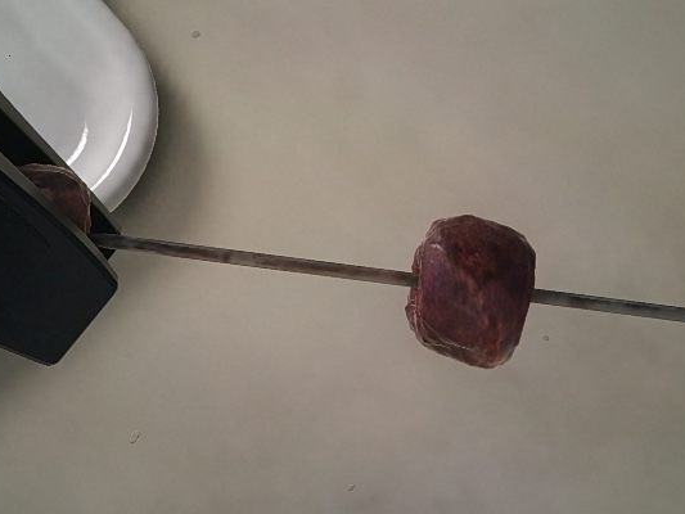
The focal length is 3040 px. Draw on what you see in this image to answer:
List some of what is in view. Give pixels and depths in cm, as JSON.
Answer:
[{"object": "metal skewer", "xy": [97, 240], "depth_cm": 55.5}, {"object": "dark red date", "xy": [458, 280], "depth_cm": 55.2}]

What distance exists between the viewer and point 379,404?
2.213 feet

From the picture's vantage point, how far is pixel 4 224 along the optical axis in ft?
1.760

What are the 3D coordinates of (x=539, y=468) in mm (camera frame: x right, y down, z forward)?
(43, 46, 669)

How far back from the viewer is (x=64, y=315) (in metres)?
0.544

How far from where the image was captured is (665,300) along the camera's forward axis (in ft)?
2.231

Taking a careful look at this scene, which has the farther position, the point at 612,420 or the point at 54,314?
the point at 612,420

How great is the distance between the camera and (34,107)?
696mm

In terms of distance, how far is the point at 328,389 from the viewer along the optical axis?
67.6cm

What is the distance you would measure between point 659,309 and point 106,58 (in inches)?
7.04

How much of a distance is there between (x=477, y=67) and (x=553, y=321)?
0.063 meters

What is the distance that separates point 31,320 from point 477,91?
0.183 metres

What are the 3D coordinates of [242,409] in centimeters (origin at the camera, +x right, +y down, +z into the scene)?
(-2.2, 3.4, 67.5)

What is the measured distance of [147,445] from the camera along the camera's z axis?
0.674 metres

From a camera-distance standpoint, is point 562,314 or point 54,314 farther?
point 562,314

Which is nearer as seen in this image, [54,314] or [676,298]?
[54,314]

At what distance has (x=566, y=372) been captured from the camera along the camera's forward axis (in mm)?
676

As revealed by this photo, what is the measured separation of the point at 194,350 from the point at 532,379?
0.248 ft
